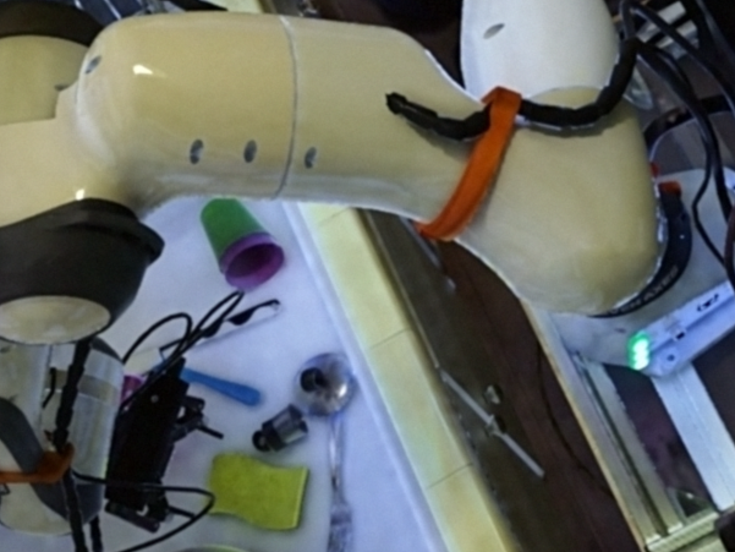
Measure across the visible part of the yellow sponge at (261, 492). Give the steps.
Real span ≈ 11.7 cm
Edges: (208, 482), (303, 501)
Span in pixels = √((303 - 208)² + (501 - 482)²) = 97 px
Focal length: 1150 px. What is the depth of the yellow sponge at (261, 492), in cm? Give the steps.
Depth = focal length × real span / span in pixels = 1150 × 11.7 / 97 = 138.7 cm
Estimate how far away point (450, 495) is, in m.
1.102
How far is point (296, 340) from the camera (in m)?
1.395
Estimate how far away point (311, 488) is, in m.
1.336
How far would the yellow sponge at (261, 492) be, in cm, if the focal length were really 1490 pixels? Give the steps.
Depth = focal length × real span / span in pixels = 1490 × 11.7 / 97 = 179.7 cm
